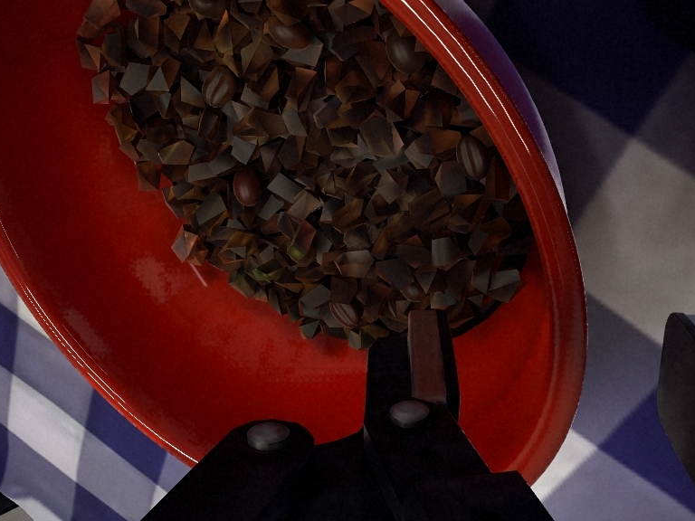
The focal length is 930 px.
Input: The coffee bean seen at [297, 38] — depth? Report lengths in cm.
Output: 20.2 cm.
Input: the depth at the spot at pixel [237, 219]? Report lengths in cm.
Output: 25.2 cm.
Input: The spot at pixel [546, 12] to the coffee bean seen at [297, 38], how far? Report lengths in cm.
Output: 5.4 cm.
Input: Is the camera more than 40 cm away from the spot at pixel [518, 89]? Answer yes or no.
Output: No.
